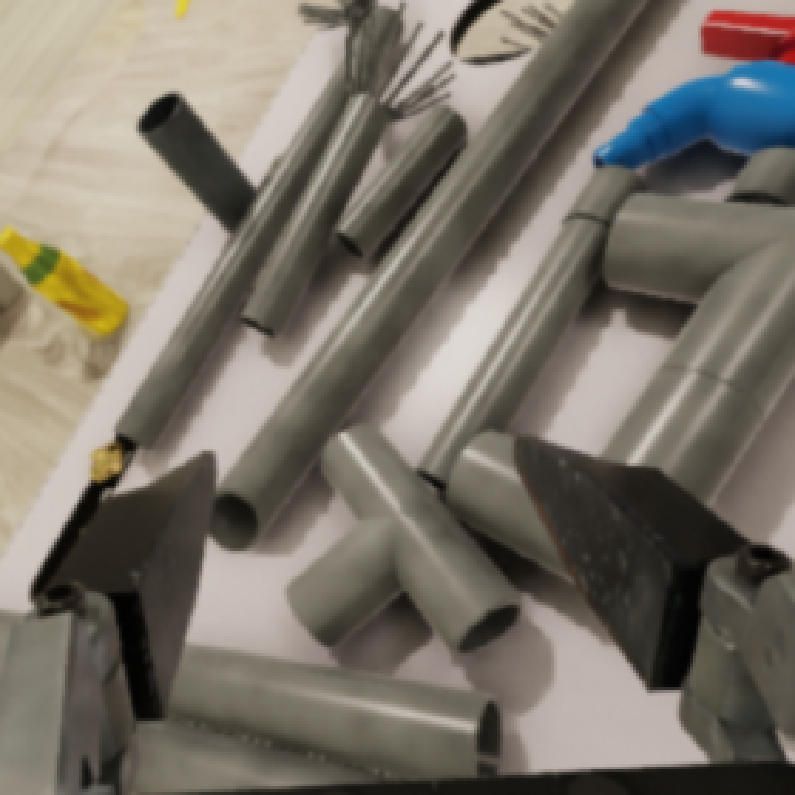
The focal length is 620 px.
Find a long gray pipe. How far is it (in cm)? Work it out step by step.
Location: (506, 134)
Opposite edges: (434, 189), (485, 226)
Apparent size = √((485 - 434)² + (226 - 189)²) = 63 px
Real size ≈ 2.6 cm
Distance from the camera = focal length × real size / apparent size = 620 × 2.6 / 63 = 25.6 cm
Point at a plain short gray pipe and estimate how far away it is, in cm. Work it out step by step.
Location: (362, 234)
Opposite edges: (346, 249), (457, 112)
Apparent size = √((457 - 346)² + (249 - 112)²) = 176 px
Real size ≈ 8.0 cm
Distance from the camera = focal length × real size / apparent size = 620 × 8.0 / 176 = 28.2 cm
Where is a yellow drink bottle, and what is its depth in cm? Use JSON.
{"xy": [89, 305], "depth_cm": 77.4}
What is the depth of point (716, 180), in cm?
23.0
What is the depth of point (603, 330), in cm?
22.6
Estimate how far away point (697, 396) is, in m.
0.170
